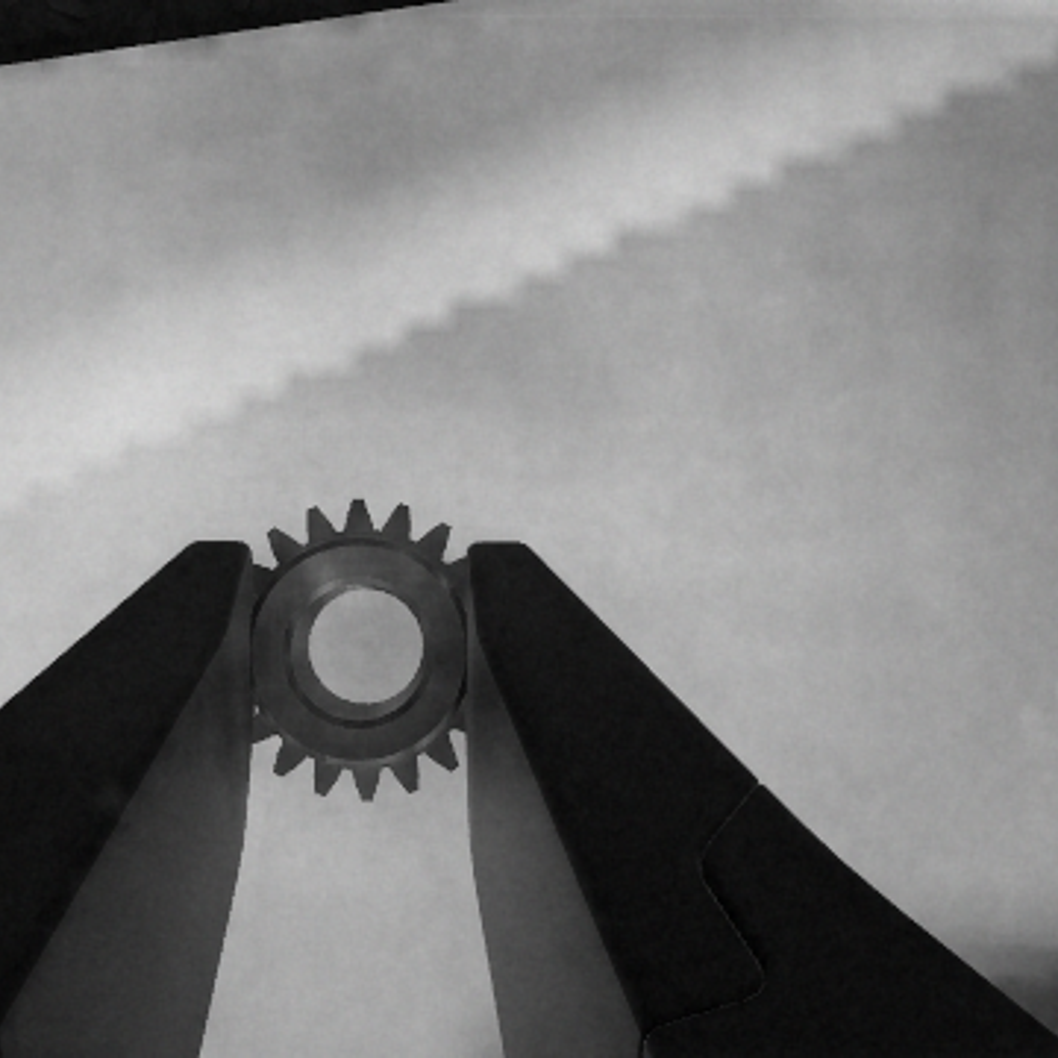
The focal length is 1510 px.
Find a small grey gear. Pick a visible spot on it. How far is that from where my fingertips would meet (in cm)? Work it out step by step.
Where the fingertips would meet: at (342, 606), depth ≈ 10.8 cm
Small grey gear: at (424, 571), depth ≈ 10.3 cm
Forward = object depth - fingertip depth = 10.3 - 10.8 = -0.5 cm
Right of the fingertips ≈ 0.6 cm
Down from the fingertips ≈ -0.3 cm
Total distance = sqrt(forward^2 + right^2 + down^2) = sqrt((-0.5)^2 + 0.6^2 + (-0.3)^2) = 0.8 cm
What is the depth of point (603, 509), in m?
0.149
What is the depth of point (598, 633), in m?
0.089
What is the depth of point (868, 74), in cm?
15.3
